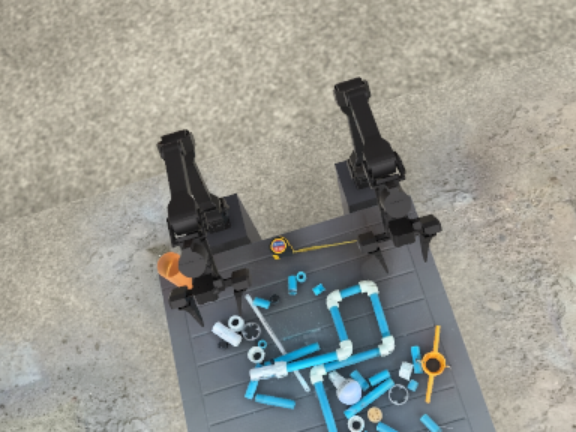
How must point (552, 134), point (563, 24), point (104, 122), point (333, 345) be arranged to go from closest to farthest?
1. point (333, 345)
2. point (552, 134)
3. point (563, 24)
4. point (104, 122)

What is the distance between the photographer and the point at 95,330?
8.672 feet

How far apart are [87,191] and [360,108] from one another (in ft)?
5.774

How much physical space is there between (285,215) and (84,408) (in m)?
1.074

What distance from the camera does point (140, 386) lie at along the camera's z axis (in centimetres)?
253.3

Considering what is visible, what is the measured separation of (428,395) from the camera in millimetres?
1613

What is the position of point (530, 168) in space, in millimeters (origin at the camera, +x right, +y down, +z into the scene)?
(951, -186, 2543)

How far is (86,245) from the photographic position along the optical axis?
2785mm

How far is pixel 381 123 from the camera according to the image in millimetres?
2727

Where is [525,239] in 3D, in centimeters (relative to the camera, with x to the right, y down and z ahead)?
(89.8, 8.8, 244.7)

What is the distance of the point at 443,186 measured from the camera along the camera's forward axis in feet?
8.460

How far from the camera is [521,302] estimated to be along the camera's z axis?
7.772 ft

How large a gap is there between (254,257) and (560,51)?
1704 millimetres

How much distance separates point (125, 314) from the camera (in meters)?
2.647

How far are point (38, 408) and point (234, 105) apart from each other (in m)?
1.470

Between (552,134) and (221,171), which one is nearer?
(552,134)

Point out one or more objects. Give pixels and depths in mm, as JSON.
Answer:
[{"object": "blue pipe assembly", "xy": [282, 371], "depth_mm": 1663}, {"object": "tape measure", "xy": [278, 248], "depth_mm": 1810}, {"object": "white led bulb", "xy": [350, 390], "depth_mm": 1614}]

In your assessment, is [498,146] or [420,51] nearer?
[498,146]
